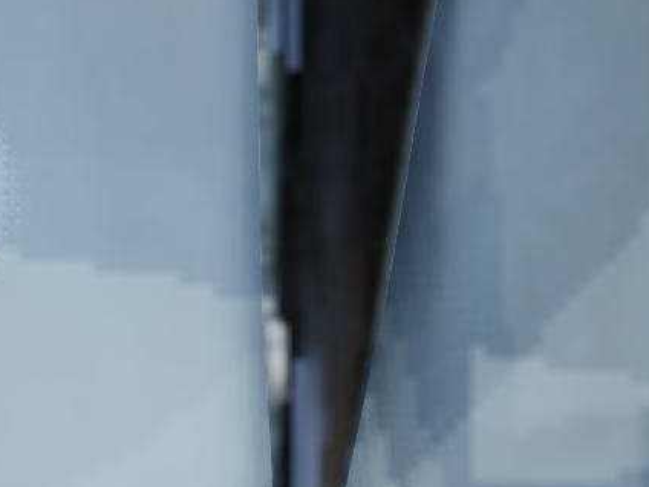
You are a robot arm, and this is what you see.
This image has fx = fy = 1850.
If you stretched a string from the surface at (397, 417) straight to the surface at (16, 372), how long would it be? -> 0.036 metres
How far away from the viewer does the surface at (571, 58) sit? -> 0.159 metres
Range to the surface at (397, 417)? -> 0.177 metres
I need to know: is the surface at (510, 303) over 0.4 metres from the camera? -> no
